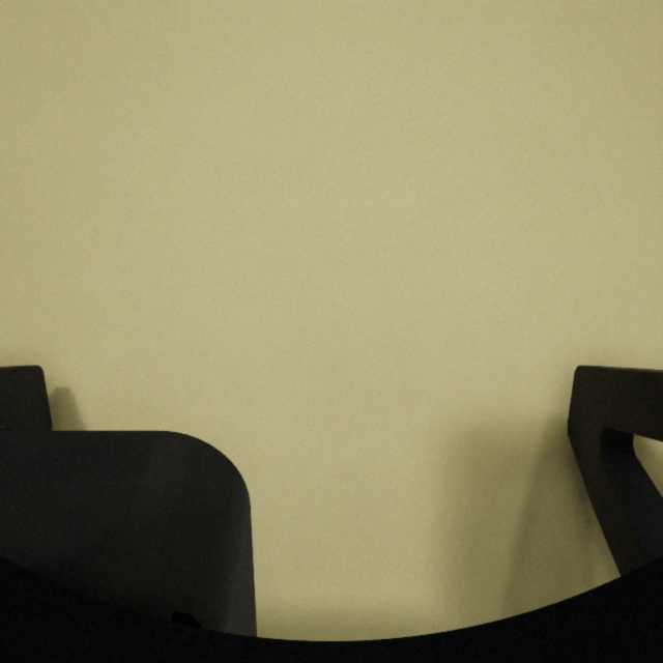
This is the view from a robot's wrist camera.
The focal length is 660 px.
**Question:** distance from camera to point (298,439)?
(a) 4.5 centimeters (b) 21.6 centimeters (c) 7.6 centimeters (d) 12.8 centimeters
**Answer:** (d) 12.8 centimeters

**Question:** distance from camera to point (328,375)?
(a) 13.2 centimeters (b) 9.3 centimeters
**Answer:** (a) 13.2 centimeters

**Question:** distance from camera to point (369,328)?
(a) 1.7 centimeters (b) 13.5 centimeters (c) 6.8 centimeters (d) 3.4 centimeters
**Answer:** (b) 13.5 centimeters

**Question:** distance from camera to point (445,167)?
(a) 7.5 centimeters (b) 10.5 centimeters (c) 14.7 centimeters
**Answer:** (c) 14.7 centimeters

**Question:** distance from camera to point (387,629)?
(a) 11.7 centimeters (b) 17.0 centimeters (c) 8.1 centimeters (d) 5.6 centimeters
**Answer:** (a) 11.7 centimeters

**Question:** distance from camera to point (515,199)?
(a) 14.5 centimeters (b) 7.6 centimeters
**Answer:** (a) 14.5 centimeters

